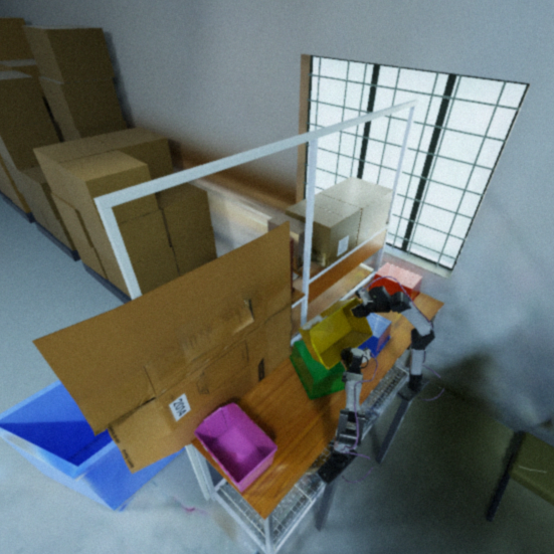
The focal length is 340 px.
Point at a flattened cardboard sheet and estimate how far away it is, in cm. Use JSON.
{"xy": [142, 394], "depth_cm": 126.2}
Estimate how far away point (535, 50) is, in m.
1.56
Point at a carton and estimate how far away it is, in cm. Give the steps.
Position in the image: (373, 222)
Endpoints: (347, 178), (381, 229)
Apparent size = √((381 − 347)² + (229 − 178)²) = 61 px
Actual size ≈ 40.0 cm
Depth = focal length × actual size ÷ apparent size = 340 × 40.0 ÷ 61 = 223.0 cm
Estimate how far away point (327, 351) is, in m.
1.74
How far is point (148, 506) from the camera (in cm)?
222.0
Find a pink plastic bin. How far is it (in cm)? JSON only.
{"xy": [225, 429], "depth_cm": 166.0}
